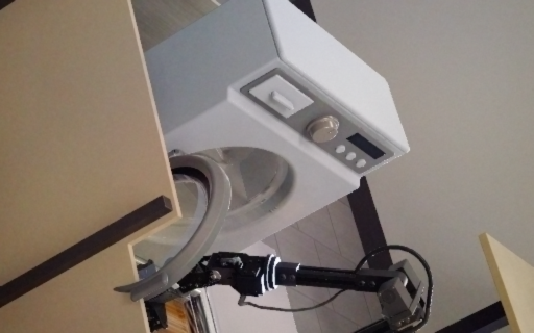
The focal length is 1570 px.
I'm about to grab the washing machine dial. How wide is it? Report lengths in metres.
0.05 meters.
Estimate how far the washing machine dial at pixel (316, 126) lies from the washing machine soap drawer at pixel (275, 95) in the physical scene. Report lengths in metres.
0.12 meters.
